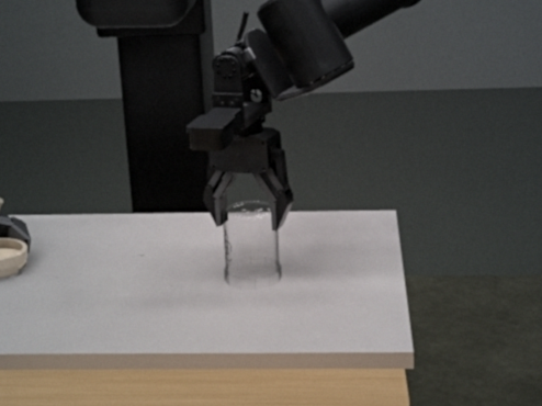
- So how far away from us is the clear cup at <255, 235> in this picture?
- 1.26 m
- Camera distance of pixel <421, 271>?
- 3.08 m
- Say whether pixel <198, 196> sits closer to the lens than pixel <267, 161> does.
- no
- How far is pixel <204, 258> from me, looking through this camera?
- 1.39 m
